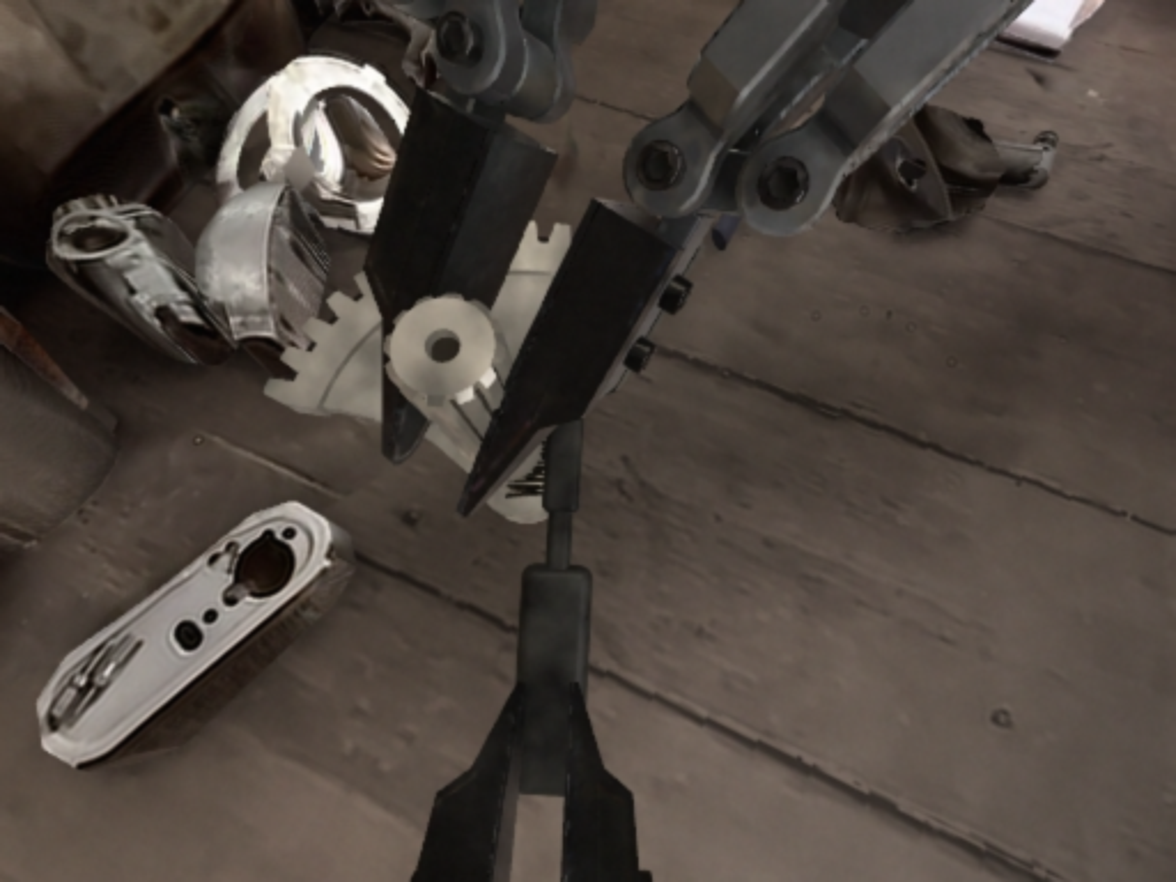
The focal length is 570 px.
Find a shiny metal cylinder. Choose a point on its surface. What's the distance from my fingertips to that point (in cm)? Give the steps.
Where the fingertips would meet: pixel (549, 682), depth: about 13.4 cm
Shiny metal cylinder: pixel (164, 306), depth: about 28.4 cm
Ahead = object depth - fingertip depth = 28.4 - 13.4 = 15.0 cm
Right of the fingertips: about -20.4 cm
Down from the fingertips: about -12.5 cm
Distance = sqrt(ahead^2 + right^2 + down^2) = sqrt(15.0^2 + (-20.4)^2 + (-12.5)^2) = 28.2 cm
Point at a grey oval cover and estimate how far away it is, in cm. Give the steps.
Location: (136, 662)
Edges: (157, 590), (237, 695)
Size in the image = sqrt((237 - 157)^2 + (695 - 590)^2) = 132 px
Actual size: about 5.8 cm
Distance from the camera = focal length * actual size / size in the image = 570 * 5.8 / 132 = 25.0 cm
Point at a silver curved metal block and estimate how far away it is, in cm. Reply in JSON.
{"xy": [269, 265], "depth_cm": 29.1}
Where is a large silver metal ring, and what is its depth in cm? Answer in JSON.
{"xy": [318, 74], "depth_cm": 33.0}
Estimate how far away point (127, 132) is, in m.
0.328
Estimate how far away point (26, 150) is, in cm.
29.3
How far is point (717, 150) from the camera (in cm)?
6.2
